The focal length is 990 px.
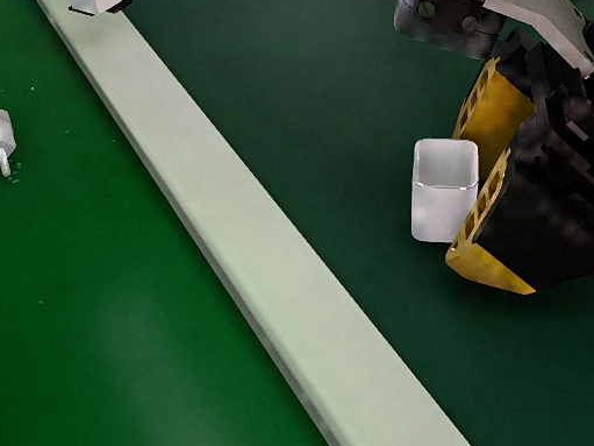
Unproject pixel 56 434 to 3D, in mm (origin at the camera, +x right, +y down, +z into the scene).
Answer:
(-92, 81, 385)

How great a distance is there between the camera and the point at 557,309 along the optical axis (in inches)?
16.32

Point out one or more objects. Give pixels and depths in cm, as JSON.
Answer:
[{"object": "white adapter shell", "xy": [458, 162], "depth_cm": 46.7}]

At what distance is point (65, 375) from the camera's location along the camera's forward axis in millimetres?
410

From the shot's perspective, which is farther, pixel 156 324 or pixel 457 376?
pixel 156 324

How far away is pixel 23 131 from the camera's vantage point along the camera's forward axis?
1.835ft

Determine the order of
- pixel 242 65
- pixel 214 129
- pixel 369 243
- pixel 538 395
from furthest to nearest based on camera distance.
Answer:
pixel 242 65 > pixel 214 129 > pixel 369 243 > pixel 538 395

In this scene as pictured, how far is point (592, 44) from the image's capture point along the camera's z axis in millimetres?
390

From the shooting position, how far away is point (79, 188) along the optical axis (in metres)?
0.51

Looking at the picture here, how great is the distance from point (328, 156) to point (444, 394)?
6.74 inches

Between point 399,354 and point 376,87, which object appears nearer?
point 399,354

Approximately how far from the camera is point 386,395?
0.38 meters

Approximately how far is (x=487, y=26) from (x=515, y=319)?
122 mm

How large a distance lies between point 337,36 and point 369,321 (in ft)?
0.85

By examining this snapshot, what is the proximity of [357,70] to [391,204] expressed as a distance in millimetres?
132

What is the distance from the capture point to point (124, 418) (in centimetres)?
39.0

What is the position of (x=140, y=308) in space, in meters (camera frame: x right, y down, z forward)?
(-0.069, 0.037, 0.440)

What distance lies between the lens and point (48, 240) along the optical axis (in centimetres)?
48.1
